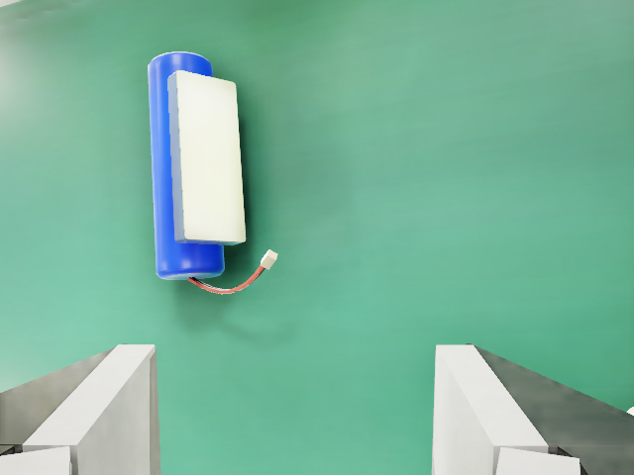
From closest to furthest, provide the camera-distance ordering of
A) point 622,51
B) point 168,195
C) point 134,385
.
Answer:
point 134,385 < point 622,51 < point 168,195

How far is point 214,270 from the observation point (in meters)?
0.190

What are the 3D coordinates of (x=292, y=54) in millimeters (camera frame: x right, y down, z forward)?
(-7, -55, 203)

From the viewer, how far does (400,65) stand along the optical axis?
0.619 ft

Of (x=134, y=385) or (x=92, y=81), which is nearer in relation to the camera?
(x=134, y=385)

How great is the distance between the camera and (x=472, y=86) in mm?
180

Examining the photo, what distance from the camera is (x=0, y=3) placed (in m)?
0.256

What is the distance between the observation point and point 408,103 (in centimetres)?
18.6

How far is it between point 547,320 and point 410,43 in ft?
0.276

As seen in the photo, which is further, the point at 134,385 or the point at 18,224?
the point at 18,224

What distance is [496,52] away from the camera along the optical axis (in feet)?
0.584

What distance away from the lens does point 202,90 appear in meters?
0.191

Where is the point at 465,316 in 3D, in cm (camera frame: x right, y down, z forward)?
(3.8, 2.0, 17.3)

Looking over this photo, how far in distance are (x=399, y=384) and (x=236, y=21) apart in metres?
0.123

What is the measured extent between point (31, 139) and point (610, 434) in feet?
0.729

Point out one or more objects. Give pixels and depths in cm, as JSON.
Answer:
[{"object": "blue battery pack", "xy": [208, 129], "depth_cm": 19.0}]

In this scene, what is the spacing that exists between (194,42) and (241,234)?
0.071 metres

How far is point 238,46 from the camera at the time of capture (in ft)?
0.694
